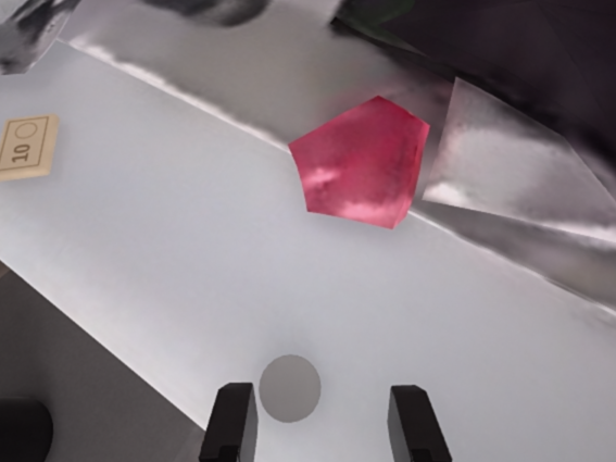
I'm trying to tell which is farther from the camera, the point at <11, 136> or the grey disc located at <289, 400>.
The point at <11, 136>
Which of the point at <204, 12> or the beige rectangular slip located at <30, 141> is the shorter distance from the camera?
The beige rectangular slip located at <30, 141>
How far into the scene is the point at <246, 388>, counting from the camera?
Roughly 8.7 cm
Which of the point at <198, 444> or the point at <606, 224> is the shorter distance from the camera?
The point at <606, 224>
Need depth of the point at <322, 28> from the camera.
Roughly 21.8 cm
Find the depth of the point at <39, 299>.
Roughly 62.4 cm
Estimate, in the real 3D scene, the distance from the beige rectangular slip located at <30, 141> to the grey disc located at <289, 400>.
Roughly 17.5 cm
